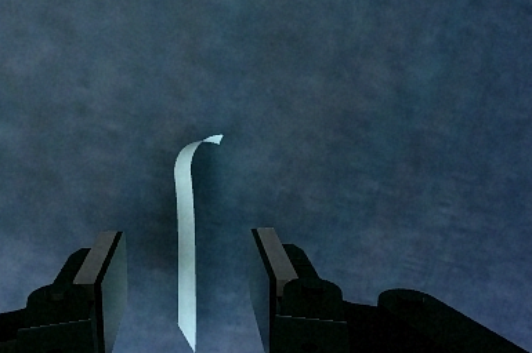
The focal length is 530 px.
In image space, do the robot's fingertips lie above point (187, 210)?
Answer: no
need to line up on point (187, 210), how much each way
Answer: 0 mm to the left; 12 mm up
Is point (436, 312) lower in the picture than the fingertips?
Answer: yes
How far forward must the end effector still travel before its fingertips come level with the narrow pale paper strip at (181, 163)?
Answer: 22 mm
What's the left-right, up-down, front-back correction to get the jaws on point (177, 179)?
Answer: 3 mm to the left; 19 mm up; 26 mm forward
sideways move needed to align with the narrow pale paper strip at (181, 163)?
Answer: 2 mm to the left
